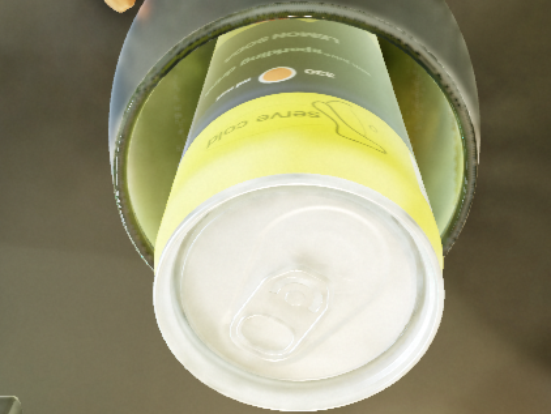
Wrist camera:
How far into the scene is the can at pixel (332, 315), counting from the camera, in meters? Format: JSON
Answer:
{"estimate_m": 0.138}
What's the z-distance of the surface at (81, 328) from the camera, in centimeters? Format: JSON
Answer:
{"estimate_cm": 33.4}
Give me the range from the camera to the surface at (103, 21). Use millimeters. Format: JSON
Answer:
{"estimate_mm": 265}
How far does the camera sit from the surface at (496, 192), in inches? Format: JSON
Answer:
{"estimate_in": 11.7}
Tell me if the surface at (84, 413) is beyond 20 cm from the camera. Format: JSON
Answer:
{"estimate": true}
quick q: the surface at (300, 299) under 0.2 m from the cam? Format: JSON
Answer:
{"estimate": true}
